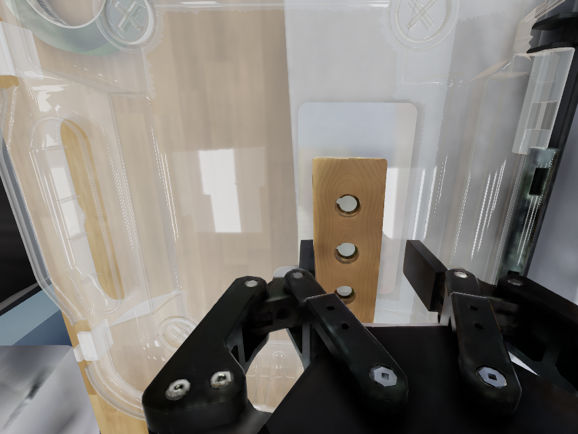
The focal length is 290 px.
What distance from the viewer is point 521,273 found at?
132 mm

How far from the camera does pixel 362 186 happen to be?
0.516 ft

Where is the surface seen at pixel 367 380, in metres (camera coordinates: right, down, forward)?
(0.018, 0.038, 0.065)

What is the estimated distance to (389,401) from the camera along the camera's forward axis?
0.061 metres

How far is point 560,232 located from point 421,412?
0.137m

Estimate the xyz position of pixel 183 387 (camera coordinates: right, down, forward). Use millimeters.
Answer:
(-25, 41, 71)

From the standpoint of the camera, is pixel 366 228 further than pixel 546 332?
Yes

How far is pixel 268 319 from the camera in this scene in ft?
0.381

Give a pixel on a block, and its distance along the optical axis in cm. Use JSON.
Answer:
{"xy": [366, 215], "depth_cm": 16.3}

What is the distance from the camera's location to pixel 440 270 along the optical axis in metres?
0.123

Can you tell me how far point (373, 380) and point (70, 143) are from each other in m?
0.349

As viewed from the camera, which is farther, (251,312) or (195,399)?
(251,312)

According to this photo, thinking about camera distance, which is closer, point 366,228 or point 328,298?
point 328,298

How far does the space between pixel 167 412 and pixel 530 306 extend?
0.120 m

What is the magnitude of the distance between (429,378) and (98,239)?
1.175ft

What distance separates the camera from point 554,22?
0.363ft

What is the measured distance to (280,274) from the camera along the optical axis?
12.9 centimetres

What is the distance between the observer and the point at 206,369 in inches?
2.95
